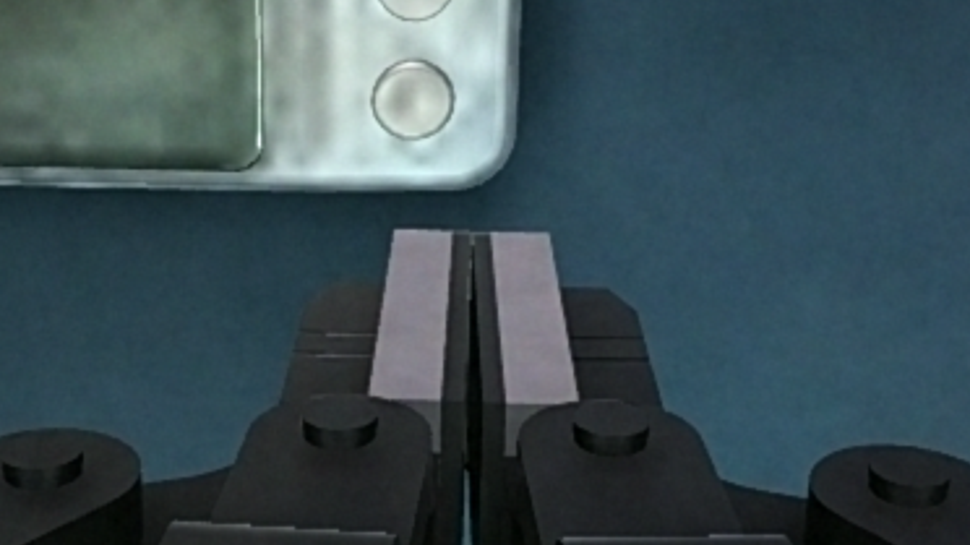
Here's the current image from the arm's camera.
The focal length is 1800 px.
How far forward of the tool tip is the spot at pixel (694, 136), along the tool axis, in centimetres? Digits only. 6.1
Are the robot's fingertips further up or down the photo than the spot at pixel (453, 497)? up
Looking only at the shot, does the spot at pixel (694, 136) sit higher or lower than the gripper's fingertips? higher
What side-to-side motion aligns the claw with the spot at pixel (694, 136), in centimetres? right by 2.7
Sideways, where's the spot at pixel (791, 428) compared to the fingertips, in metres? right by 0.040
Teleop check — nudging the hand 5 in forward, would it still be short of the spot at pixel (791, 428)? no
